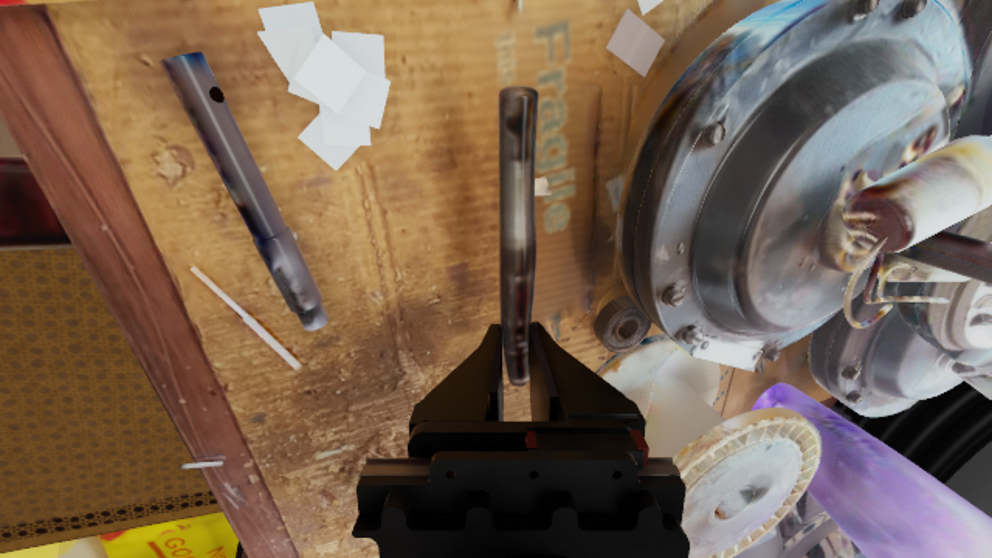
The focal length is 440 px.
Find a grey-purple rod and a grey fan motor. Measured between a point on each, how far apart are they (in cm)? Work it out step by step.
Grey-purple rod: at (200, 110), depth ≈ 15.6 cm
Grey fan motor: at (795, 151), depth ≈ 17.3 cm
Offset across the image ≈ 22.1 cm
Depth offset = 17.3 − 15.6 = 1.7 cm
Total distance = √(offset across the image² + depth offset²) = √(22.1² + 1.7²) = 22.2 cm
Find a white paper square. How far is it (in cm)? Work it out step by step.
Location: (326, 84)
Opposite edges: (313, 94), (346, 54)
Size in the image = √((346 − 313)² + (94 − 54)²) = 52 px
True size ≈ 1.9 cm
Distance from the camera = focal length × true size ÷ size in the image = 440 × 1.9 ÷ 52 = 16.1 cm
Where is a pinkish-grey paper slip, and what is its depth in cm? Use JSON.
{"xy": [637, 41], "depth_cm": 20.8}
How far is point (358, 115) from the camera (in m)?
0.18
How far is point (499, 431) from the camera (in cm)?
11.6
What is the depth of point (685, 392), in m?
0.30
